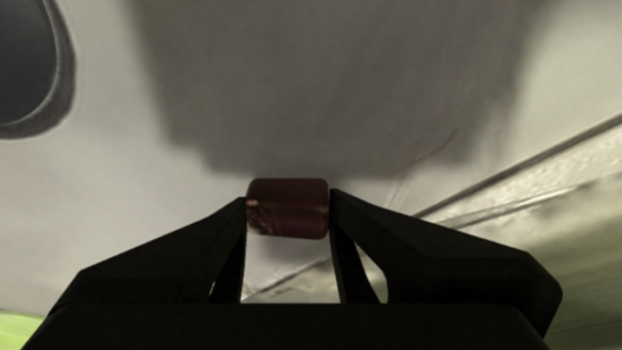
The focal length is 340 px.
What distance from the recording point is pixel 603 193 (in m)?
0.158

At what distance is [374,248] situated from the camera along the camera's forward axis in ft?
0.258

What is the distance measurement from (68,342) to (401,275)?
0.053 meters

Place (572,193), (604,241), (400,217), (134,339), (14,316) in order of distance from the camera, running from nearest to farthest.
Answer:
(134,339)
(400,217)
(572,193)
(604,241)
(14,316)

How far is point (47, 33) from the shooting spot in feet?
0.329

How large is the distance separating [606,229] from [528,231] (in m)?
0.032

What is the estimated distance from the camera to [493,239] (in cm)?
18.5

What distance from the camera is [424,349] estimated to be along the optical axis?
47mm

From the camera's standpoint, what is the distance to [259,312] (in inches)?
1.88

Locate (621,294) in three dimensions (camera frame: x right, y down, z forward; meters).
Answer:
(0.178, 0.068, 0.222)

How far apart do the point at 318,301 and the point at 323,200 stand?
15.2cm

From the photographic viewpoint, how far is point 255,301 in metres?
0.254

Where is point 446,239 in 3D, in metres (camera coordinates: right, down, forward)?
(0.024, 0.012, 0.066)

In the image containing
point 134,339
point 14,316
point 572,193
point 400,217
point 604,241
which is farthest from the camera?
point 14,316

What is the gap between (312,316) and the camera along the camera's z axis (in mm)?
48

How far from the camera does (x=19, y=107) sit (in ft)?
0.392

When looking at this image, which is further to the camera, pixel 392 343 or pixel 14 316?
pixel 14 316

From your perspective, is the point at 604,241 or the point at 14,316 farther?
the point at 14,316

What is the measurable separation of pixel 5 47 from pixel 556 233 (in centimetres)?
24.3

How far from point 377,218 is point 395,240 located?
1.4cm

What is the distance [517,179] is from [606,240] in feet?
0.230

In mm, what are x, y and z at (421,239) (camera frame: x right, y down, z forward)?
(20, 12, 65)

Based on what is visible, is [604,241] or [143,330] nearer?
[143,330]
